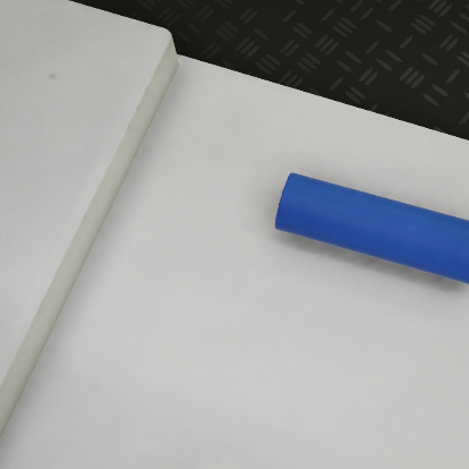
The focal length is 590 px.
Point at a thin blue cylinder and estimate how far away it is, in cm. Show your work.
Position in the image: (334, 222)
Endpoints: (376, 258), (392, 199)
Size in pixels = √((392 - 376)² + (258 - 199)²) = 61 px
True size ≈ 1.4 cm
Depth = focal length × true size / size in pixels = 590 × 1.4 / 61 = 13.5 cm
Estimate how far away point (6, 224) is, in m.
0.142
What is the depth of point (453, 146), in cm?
15.8
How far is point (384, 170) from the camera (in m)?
0.157
